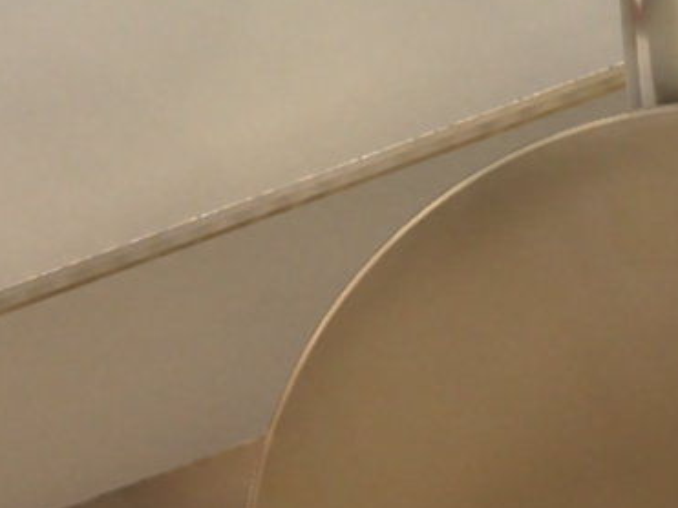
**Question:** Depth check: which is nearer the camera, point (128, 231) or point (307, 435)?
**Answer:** The nearer to the camera, of point (128, 231) and point (307, 435), is point (307, 435).

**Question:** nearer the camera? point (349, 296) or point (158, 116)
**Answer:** Between point (349, 296) and point (158, 116), the one that comes first in depth is point (349, 296).

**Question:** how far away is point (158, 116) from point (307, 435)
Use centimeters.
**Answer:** The estimated distance from point (158, 116) to point (307, 435) is 21.1 centimetres.

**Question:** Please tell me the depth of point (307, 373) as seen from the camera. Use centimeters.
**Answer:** Point (307, 373) appears at a camera distance of 56.1 centimetres.

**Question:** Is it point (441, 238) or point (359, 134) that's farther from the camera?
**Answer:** Ranking point (441, 238) and point (359, 134) by depth, the farther comes out as point (359, 134).

